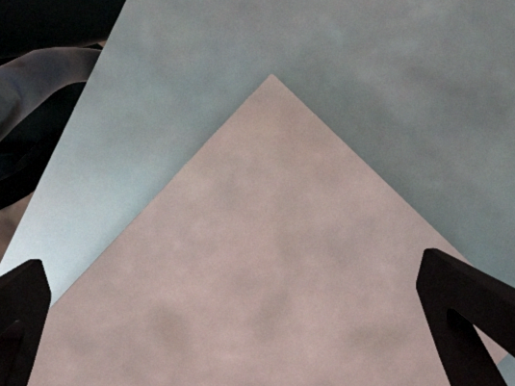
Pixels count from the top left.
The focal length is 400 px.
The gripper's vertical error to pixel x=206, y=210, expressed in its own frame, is 3.1 centimetres down.
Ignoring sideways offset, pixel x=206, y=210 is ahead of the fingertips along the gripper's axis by 6.9 centimetres.
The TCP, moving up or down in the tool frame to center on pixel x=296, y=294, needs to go 6.7 centimetres down.
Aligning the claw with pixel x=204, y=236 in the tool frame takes 1.1 centimetres to the left and 4.2 centimetres down.
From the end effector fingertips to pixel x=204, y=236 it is 7.8 centimetres.
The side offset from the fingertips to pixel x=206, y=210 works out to 1.0 centimetres to the left.
